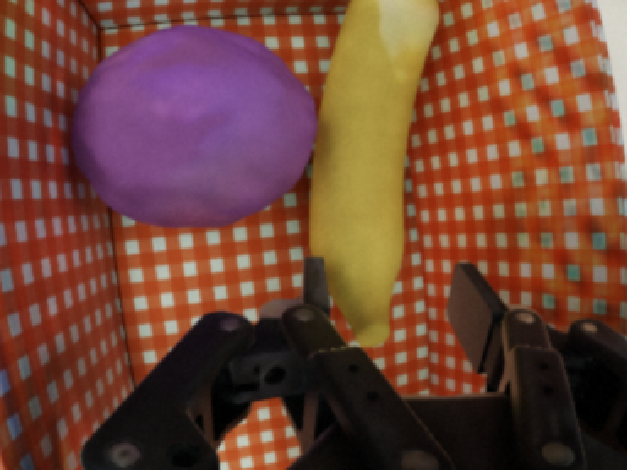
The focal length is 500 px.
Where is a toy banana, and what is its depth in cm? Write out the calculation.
Pixel: (347, 147)
Endpoints: (314, 147), (405, 161)
Span in pixels = √((405 - 314)² + (161 - 147)²) = 92 px
True span ≈ 3.4 cm
Depth = focal length × true span / span in pixels = 500 × 3.4 / 92 = 18.5 cm
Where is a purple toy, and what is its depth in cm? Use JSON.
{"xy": [136, 119], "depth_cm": 12.9}
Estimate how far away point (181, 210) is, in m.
0.142
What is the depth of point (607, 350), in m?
0.109
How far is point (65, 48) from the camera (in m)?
0.146
